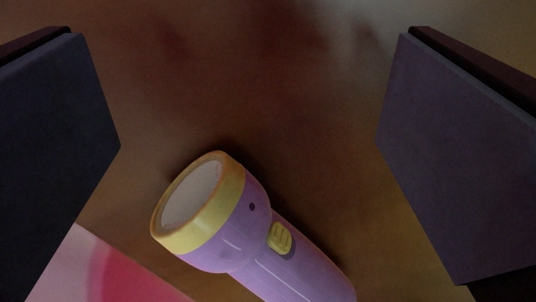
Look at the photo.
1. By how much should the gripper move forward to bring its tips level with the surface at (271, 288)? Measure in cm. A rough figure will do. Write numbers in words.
One centimetre
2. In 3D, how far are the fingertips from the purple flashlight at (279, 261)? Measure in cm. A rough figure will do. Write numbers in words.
Nine centimetres
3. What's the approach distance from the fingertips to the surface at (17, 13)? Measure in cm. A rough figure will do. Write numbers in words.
Six centimetres
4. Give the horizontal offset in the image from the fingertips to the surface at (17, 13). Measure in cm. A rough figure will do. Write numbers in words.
Nine centimetres left
